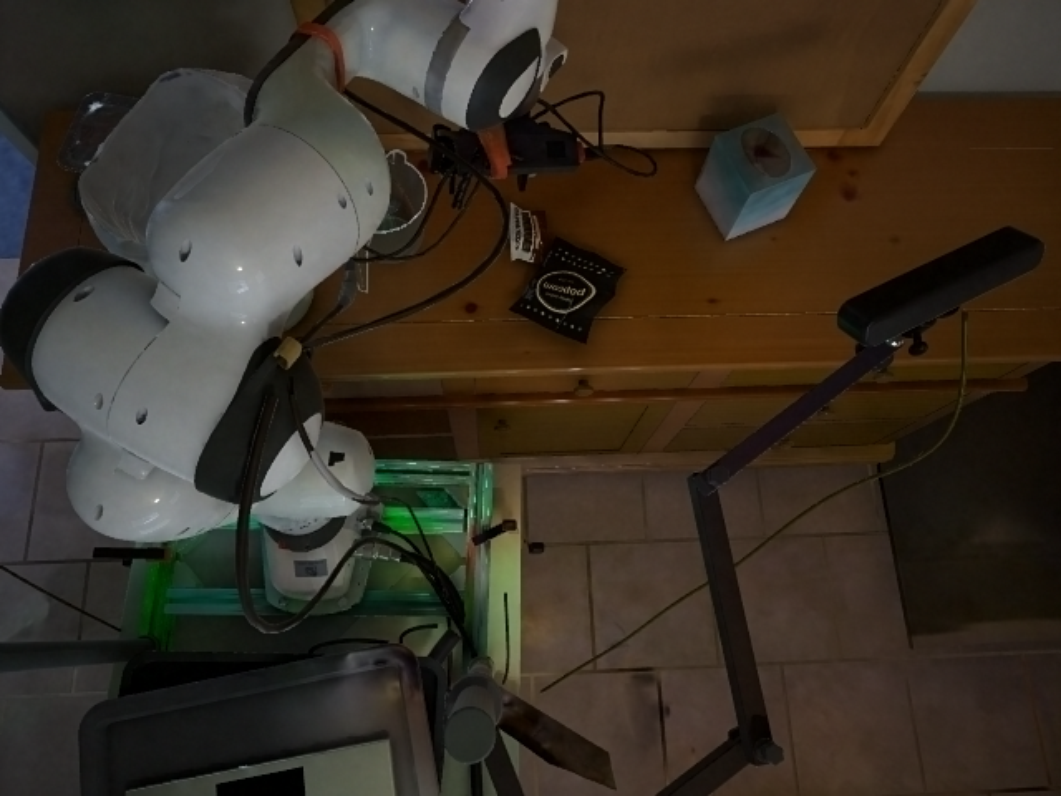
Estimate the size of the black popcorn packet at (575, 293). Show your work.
Physical size ~ 11.6 cm
Edge pixels: (535, 272), (601, 307)
Apparent size = sqrt((601 - 535)**2 + (307 - 272)**2) = 75 px
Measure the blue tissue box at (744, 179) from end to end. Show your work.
Physical size ~ 17.1 cm
Edge pixels: (703, 203), (802, 146)
Apparent size = sqrt((802 - 703)**2 + (203 - 146)**2) = 114 px
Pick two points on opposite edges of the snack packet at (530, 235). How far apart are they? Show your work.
Physical size ~ 8.5 cm
Edge pixels: (528, 262), (532, 210)
Apparent size = sqrt((532 - 528)**2 + (262 - 210)**2) = 52 px
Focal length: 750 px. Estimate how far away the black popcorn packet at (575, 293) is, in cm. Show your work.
Distance = focal length * physical size / apparent size = 750 * 11.6 / 75 = 116.0 cm
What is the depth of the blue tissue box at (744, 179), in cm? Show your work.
Distance = focal length * physical size / apparent size = 750 * 17.1 / 114 = 112.5 cm
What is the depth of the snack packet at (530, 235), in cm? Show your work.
Distance = focal length * physical size / apparent size = 750 * 8.5 / 52 = 122.6 cm
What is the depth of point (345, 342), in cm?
113.6
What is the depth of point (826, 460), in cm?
195.7
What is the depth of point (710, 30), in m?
1.044
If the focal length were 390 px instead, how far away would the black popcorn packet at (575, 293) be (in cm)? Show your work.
Distance = focal length * physical size / apparent size = 390 * 11.6 / 75 = 60.3 cm
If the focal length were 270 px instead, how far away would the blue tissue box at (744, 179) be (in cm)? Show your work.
Distance = focal length * physical size / apparent size = 270 * 17.1 / 114 = 40.5 cm
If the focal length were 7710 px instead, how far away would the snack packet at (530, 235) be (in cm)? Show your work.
Distance = focal length * physical size / apparent size = 7710 * 8.5 / 52 = 1260.3 cm
